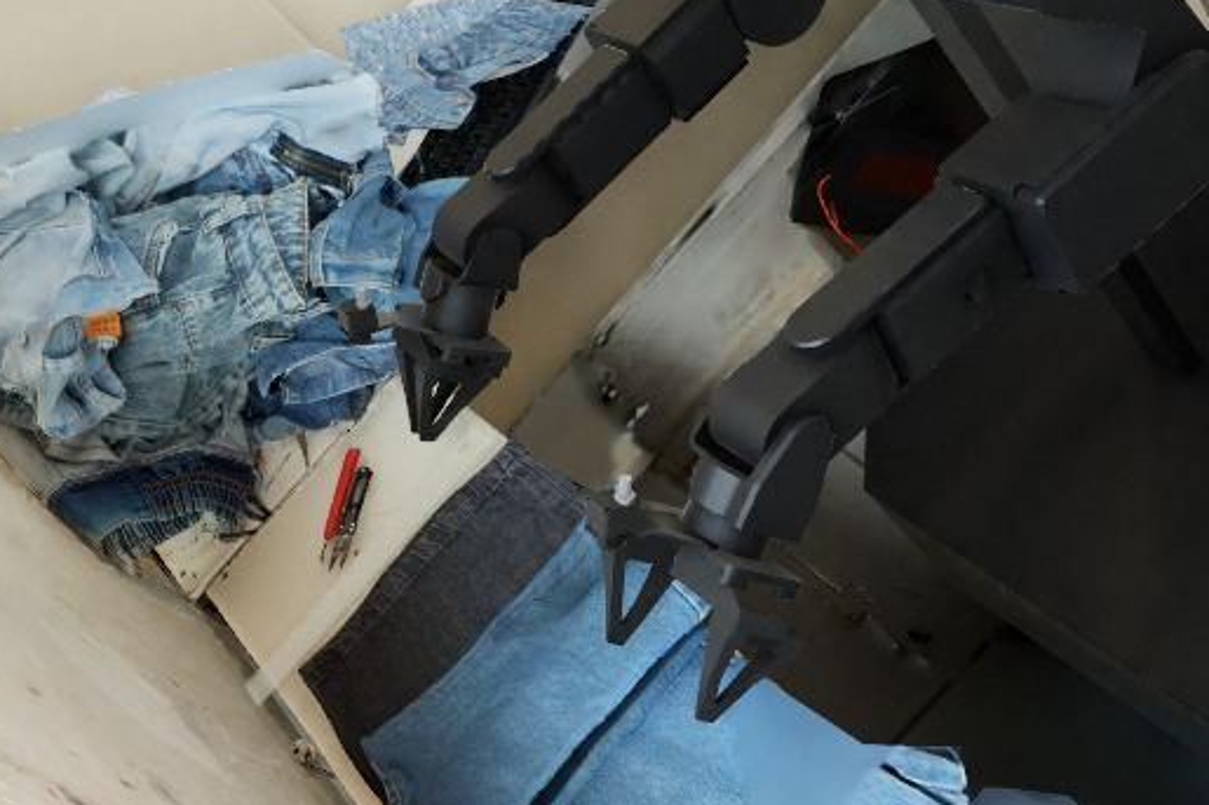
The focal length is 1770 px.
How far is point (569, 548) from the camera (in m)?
1.366
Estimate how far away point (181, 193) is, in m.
1.719
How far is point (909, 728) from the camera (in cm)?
198.1
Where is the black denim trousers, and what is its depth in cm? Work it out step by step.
Position in the image: (496, 510)
Endpoints: (340, 745), (532, 455)
Size in the image = sqrt((532 - 340)^2 + (745 - 455)^2) = 348 px
Physical size ≈ 28.3 cm
Depth = focal length * physical size / size in the image = 1770 * 28.3 / 348 = 143.9 cm
